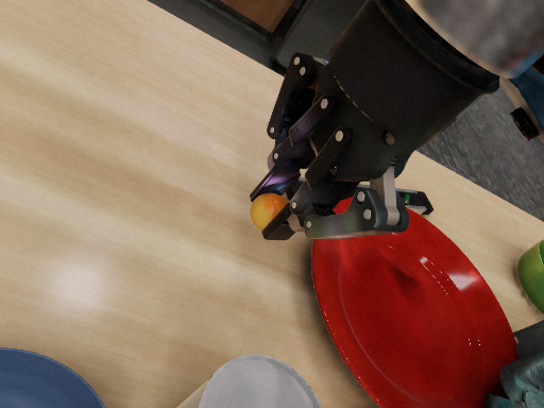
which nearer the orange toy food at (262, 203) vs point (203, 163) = orange toy food at (262, 203)
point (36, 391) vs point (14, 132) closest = point (36, 391)
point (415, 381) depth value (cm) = 43
